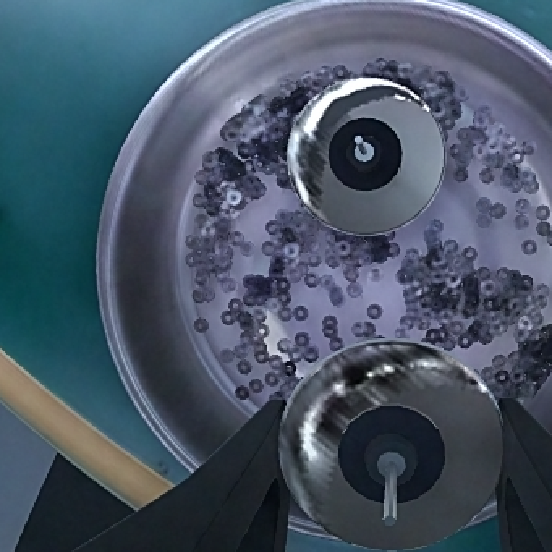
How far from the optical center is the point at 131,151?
141mm

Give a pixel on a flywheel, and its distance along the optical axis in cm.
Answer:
(356, 476), 9.8 cm

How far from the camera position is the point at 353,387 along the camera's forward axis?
9.9 cm

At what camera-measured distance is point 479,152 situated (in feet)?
0.47

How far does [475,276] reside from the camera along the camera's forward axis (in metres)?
0.14

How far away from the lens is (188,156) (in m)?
0.15

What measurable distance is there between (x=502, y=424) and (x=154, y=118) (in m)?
0.10

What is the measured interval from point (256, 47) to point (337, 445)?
0.09m

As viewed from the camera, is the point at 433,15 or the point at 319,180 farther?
the point at 319,180

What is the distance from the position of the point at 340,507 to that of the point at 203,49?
0.10 metres

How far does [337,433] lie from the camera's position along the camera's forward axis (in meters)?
0.10

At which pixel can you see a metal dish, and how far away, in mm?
(476, 49), 128 mm

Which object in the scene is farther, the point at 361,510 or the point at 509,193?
the point at 509,193

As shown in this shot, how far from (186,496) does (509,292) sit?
3.92 inches

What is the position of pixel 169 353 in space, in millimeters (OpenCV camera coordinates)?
(-28, 20, 155)

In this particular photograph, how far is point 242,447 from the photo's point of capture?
0.09 meters

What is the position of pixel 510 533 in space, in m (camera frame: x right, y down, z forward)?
(0.037, 0.044, 0.089)

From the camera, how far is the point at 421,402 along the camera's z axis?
0.10m

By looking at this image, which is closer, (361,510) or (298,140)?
(361,510)
